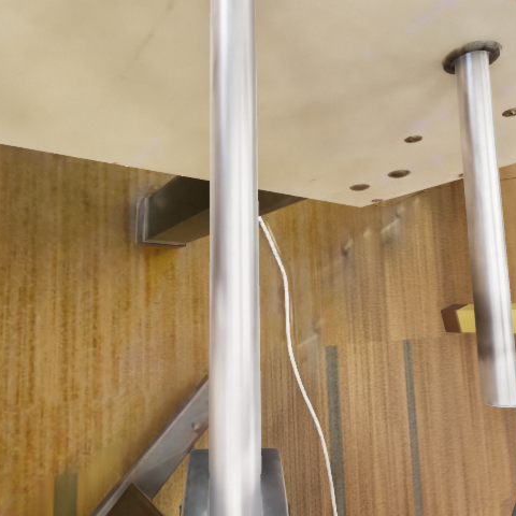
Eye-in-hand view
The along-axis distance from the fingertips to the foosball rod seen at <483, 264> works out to 8cm.
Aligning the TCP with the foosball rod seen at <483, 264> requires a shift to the right.
